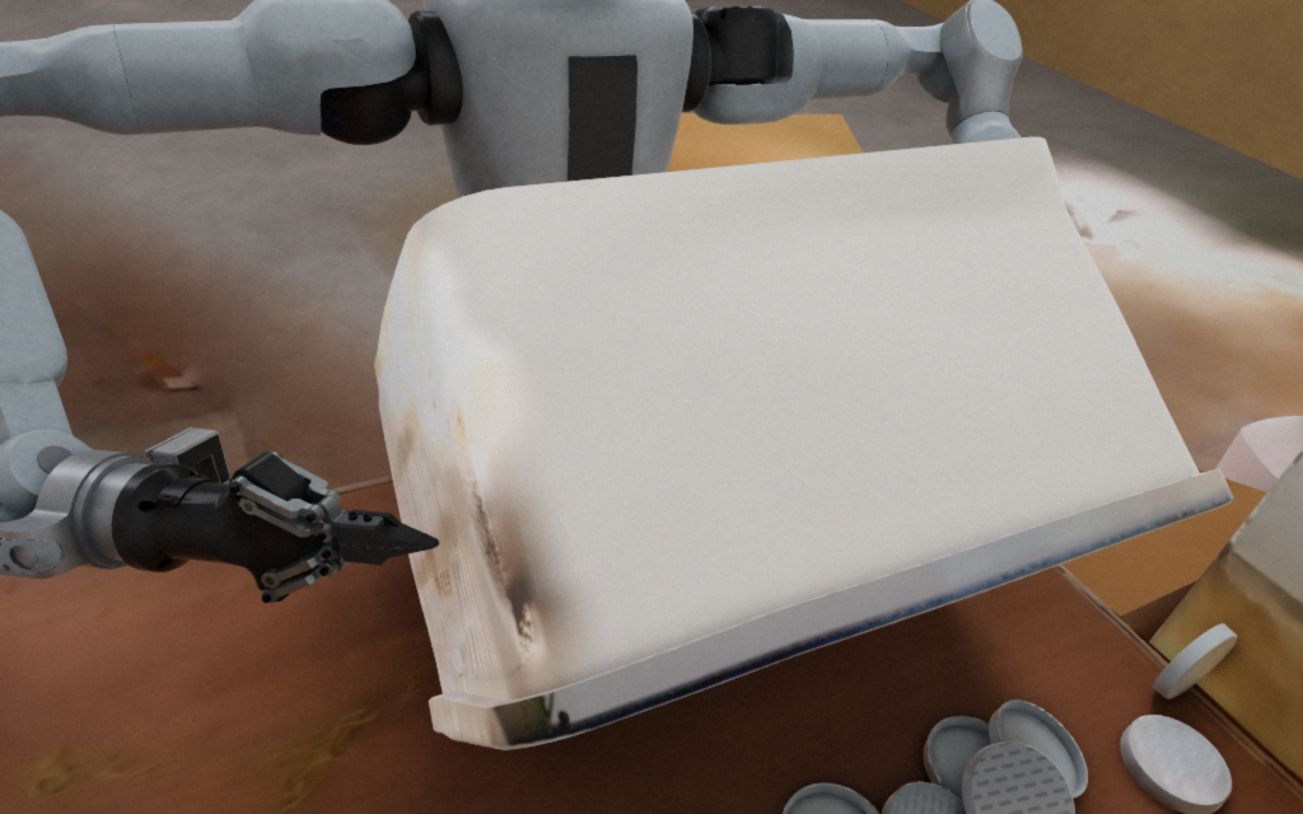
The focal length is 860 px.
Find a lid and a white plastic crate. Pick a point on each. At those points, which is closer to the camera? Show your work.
Lid: at (1154, 766), depth: about 75.6 cm
White plastic crate: at (869, 441), depth: about 53.1 cm
Comparison: 53.1 < 75.6
Closer: white plastic crate
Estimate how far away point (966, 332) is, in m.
0.59
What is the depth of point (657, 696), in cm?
42.5
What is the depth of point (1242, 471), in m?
1.80
